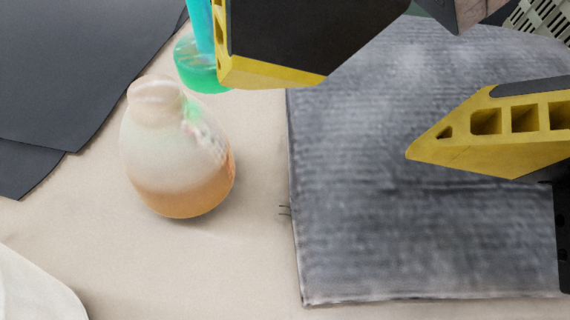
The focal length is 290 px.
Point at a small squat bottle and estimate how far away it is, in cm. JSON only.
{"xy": [155, 134], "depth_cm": 14.3}
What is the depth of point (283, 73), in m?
0.094
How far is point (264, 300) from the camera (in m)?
0.177
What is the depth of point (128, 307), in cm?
16.9
